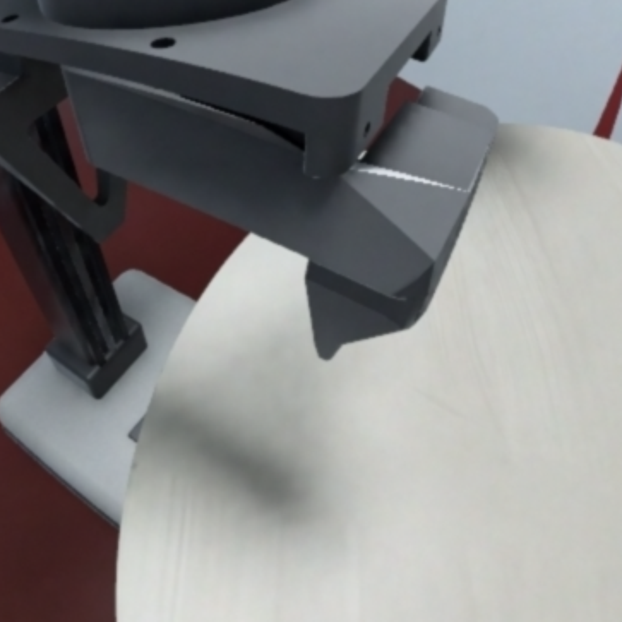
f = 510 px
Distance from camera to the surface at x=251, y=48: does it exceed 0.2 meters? No.
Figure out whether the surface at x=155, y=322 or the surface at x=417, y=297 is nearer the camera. The surface at x=417, y=297.
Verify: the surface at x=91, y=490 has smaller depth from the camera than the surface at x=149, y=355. Yes.
